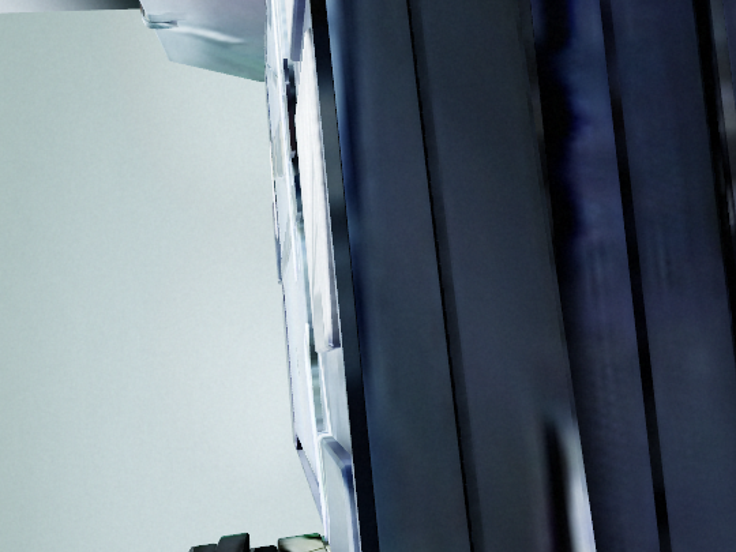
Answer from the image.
Q1. Say how far the tablet housing at 492,446 is from the spot at 428,239. Report lengths in cm.
A1. 2.4 cm.

Q2. Depth reading at the spot at 502,285, in cm?
A2. 9.1 cm.

Q3. What's the z-distance of the tablet housing at 492,446 from the camera, in cm?
A3. 8.9 cm.

Q4. The spot at 721,549: less than 6 cm from camera?
A4. No.

